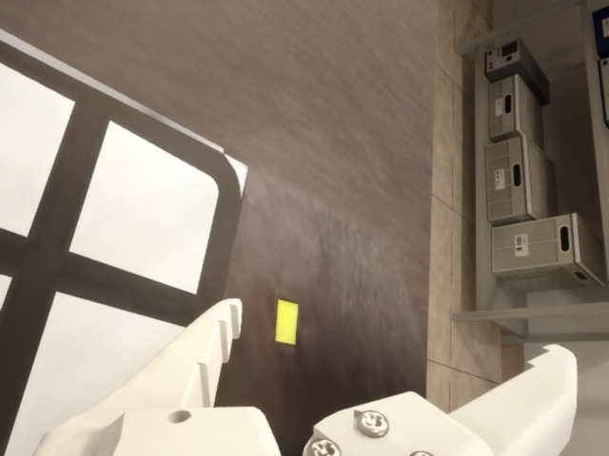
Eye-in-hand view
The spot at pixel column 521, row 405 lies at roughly 4.2in from the camera.
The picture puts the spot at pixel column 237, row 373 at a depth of 8.2in.
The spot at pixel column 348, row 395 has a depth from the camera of 10.0in.
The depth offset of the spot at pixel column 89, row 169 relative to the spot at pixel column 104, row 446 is 3.8in.
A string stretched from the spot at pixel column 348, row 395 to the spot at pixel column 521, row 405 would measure 6.1in.
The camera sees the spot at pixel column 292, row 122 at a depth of 10.2in.
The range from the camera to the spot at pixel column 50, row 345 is 6.2in.
